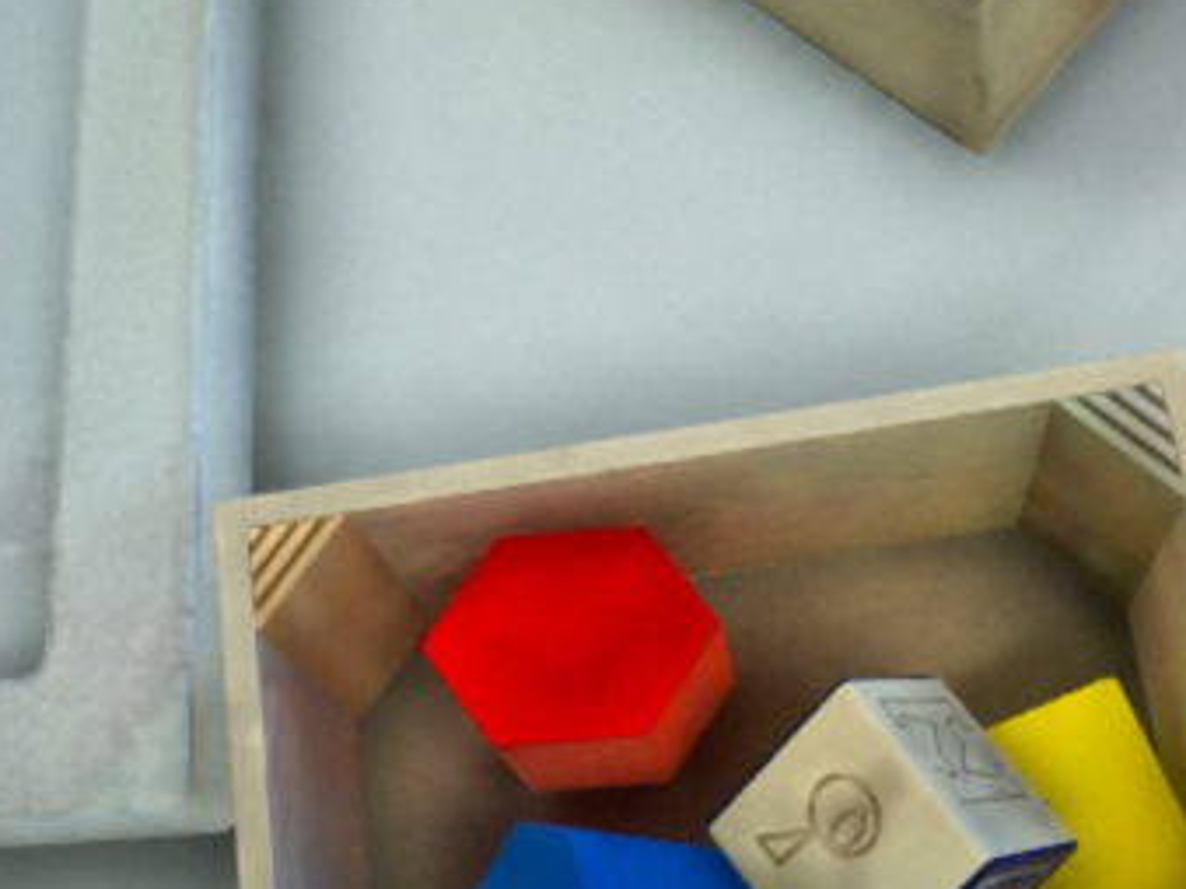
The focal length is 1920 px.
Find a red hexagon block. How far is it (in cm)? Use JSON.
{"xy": [551, 624], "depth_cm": 26.6}
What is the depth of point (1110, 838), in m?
0.265
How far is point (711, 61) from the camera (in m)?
0.342
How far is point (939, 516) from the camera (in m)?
0.296
